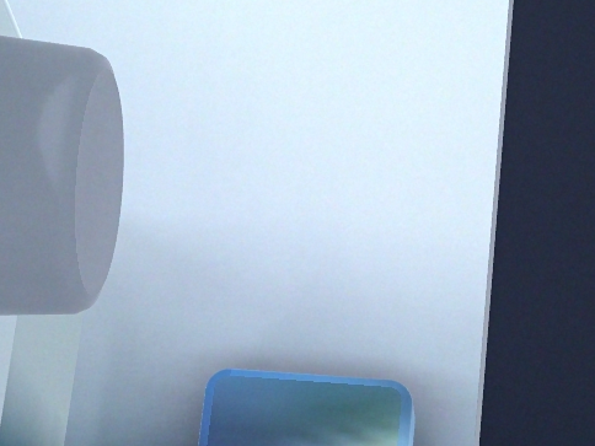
Find the depth of the grey knob seen at 12,197. A rough figure will do. Don't use digits. Answer: twenty-three inches
What distance is there between the spot at pixel 258,390 and the spot at pixel 59,191? A rough figure will do. Don't use digits. Answer: seven inches
How far back from the lens is the spot at pixel 53,95? A rough figure will do. Don't use digits. Answer: twenty-three inches
